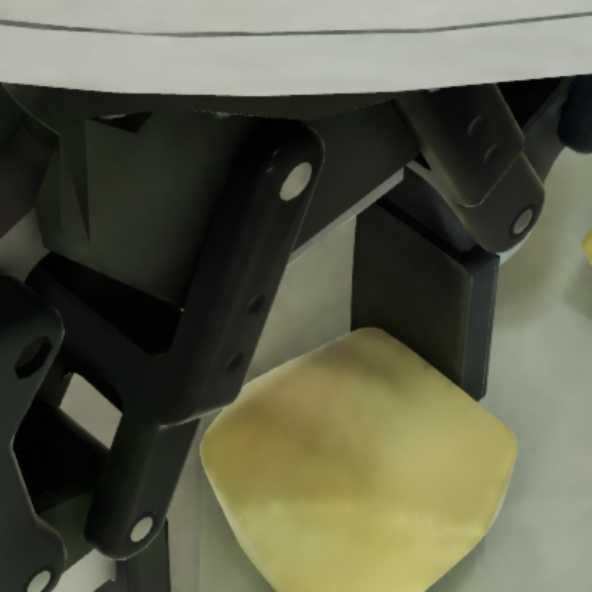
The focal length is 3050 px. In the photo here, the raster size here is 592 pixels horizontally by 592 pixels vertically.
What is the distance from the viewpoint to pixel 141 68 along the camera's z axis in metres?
0.254

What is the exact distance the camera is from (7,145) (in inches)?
14.02

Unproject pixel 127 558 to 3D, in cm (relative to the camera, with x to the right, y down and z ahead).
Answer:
(-2.2, 3.4, 39.9)

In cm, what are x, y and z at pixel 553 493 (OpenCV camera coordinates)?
(4.1, 3.1, 48.4)

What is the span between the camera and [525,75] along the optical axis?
25.8cm

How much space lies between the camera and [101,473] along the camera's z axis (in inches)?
15.53

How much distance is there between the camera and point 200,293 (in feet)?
1.219

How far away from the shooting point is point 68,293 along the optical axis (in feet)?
1.268

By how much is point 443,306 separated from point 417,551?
0.118 ft

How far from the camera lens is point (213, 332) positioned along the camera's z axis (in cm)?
37.3

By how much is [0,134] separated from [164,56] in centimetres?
10.5

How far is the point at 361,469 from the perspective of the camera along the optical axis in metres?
0.449

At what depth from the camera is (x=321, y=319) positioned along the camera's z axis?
1.658ft

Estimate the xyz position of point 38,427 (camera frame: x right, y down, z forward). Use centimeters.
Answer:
(-3.4, 1.7, 39.8)

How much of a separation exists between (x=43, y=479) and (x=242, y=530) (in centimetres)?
7.4
